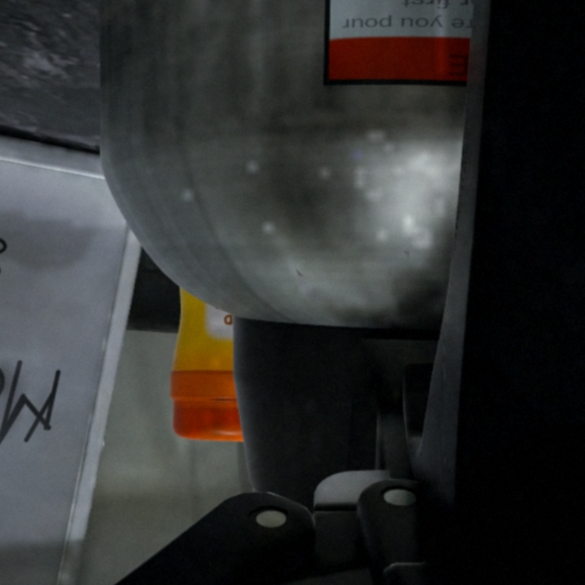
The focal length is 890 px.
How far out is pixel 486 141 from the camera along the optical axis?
9.9 centimetres

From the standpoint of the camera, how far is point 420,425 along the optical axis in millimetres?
147

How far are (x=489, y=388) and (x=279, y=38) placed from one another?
0.073 m

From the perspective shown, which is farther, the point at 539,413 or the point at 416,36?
the point at 416,36

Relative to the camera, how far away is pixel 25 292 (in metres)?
0.548

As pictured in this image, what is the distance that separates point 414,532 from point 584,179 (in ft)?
0.162

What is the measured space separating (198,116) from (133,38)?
27 millimetres

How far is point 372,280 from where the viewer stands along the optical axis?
0.156 metres

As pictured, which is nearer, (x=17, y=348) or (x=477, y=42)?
(x=477, y=42)

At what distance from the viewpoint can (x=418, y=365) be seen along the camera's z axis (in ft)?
0.540

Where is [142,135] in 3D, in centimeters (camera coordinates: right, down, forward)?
(-2.8, -3.0, 16.8)

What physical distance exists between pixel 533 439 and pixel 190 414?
33.8 cm

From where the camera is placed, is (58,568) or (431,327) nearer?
(431,327)

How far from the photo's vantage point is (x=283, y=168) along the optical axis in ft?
0.488

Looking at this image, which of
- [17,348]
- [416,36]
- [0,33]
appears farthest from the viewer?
[17,348]

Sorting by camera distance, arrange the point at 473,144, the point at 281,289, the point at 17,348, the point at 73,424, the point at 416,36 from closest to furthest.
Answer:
the point at 473,144 < the point at 416,36 < the point at 281,289 < the point at 17,348 < the point at 73,424

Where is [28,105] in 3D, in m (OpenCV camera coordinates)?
(-0.140, -0.099, 0.472)

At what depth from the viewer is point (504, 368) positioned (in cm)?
10.3

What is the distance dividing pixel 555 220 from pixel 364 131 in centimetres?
4.8

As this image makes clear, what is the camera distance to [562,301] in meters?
0.102

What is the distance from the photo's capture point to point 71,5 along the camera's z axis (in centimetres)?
35.0

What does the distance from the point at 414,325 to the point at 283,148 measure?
45 mm

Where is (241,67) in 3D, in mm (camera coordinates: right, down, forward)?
(-9, -38, 150)
